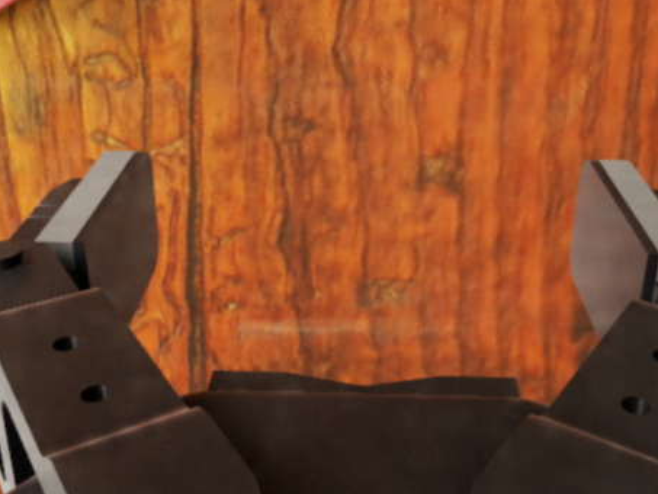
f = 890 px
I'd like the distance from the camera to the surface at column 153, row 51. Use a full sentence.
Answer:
The surface at column 153, row 51 appears at a camera distance of 17.9 inches.
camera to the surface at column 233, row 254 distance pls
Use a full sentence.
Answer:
From where the picture was taken, the surface at column 233, row 254 is about 19.9 inches away.
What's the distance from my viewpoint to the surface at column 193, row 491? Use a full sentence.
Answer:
The surface at column 193, row 491 is at a depth of 2.5 inches.
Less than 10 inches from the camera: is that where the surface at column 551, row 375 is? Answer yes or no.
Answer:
No.
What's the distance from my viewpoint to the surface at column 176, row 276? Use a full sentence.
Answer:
From the viewpoint of this photo, the surface at column 176, row 276 is 20.3 inches away.
